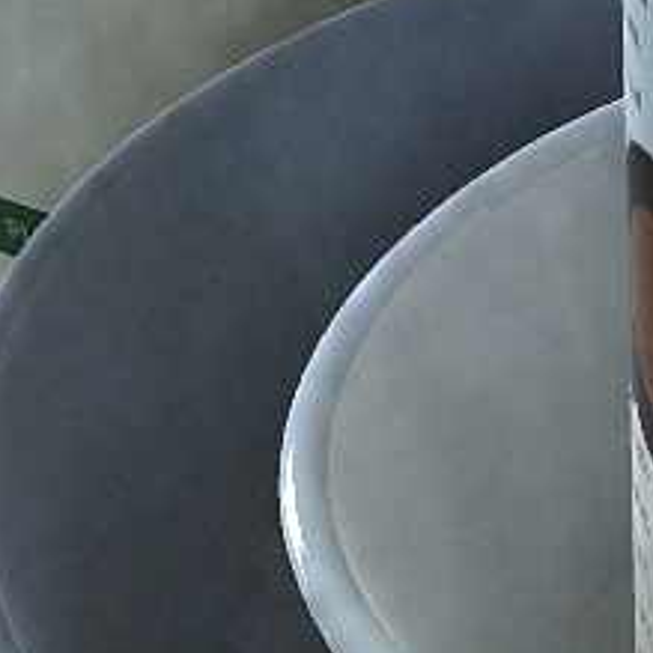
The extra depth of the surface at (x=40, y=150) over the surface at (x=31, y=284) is 8.0 cm.
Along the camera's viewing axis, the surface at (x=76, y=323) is 46.7 cm out.
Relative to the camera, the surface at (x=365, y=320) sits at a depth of 45.0 cm.
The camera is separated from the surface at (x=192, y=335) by 48.2 cm.
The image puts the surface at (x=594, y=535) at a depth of 47.2 cm.
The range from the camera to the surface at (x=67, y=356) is 46.5 cm.
